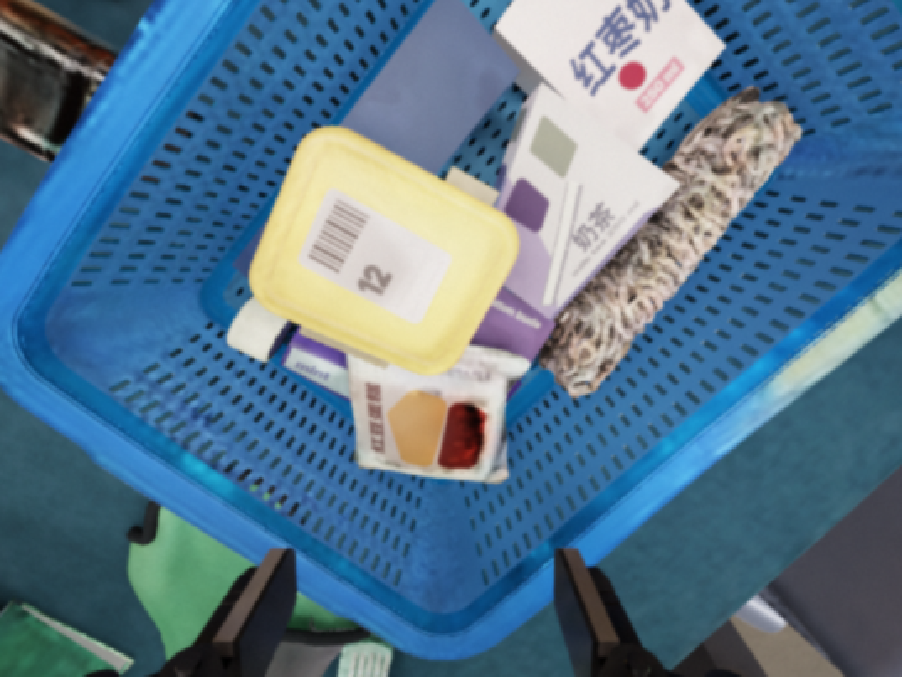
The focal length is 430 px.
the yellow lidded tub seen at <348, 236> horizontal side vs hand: left
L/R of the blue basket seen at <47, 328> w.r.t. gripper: left
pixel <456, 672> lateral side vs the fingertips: right
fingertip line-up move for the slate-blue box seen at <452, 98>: 9 mm right, then 175 mm up
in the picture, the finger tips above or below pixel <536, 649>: above
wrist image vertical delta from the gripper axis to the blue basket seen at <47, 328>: 75 mm up
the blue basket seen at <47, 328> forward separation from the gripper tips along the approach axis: 38 mm
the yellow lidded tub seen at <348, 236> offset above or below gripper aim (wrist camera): 111 mm up
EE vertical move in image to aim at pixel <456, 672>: down
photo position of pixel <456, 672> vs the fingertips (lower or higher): lower
